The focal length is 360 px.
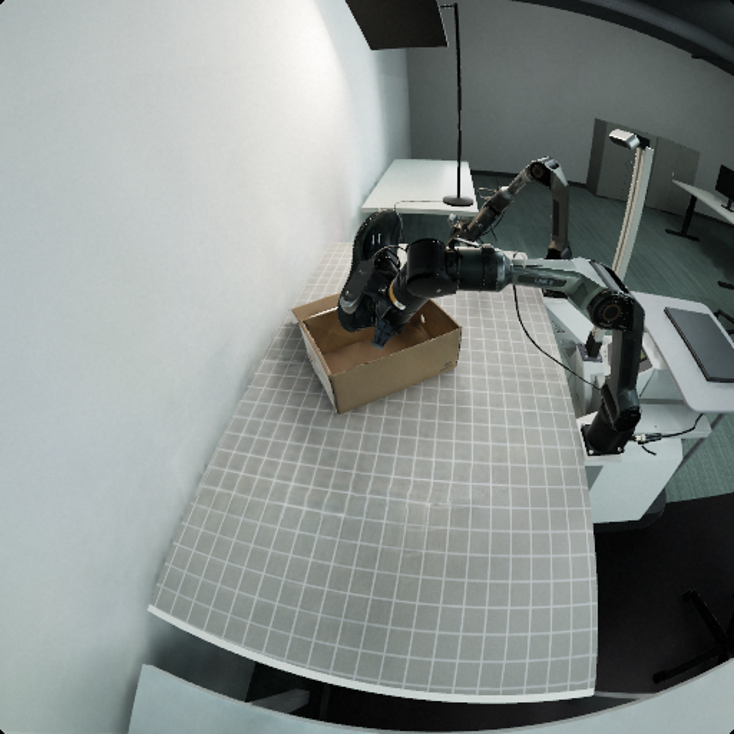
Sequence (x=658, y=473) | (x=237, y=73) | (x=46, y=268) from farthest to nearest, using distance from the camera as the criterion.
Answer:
(x=658, y=473) > (x=237, y=73) > (x=46, y=268)

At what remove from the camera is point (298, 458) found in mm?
712

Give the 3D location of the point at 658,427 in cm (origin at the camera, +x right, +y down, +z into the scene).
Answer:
(80.9, 16.9, 74.3)

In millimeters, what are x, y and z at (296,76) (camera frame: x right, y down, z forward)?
(-241, -986, 909)

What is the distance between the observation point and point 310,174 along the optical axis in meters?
1.18

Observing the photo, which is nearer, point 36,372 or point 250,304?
point 36,372

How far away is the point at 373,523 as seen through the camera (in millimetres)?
599

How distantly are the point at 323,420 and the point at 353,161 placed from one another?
155.3 centimetres

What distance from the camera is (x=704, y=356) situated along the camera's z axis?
2.269 feet

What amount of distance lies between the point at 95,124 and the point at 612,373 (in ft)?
3.10

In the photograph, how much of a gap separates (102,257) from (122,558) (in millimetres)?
509

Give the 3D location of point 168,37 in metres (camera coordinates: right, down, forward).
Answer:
(-0.372, -0.617, 0.384)

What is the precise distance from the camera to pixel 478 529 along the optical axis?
57.0 centimetres

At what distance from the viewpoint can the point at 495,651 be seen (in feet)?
1.34

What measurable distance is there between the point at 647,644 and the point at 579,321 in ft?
4.25

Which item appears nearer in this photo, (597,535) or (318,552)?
(318,552)

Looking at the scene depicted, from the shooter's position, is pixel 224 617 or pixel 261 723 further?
pixel 224 617

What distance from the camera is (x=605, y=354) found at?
0.89 metres

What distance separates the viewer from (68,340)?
375 millimetres

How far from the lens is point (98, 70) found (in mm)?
288

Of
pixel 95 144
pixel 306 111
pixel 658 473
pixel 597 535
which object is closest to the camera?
pixel 95 144

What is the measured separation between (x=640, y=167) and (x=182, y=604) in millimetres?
1222

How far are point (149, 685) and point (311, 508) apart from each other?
19.30 inches
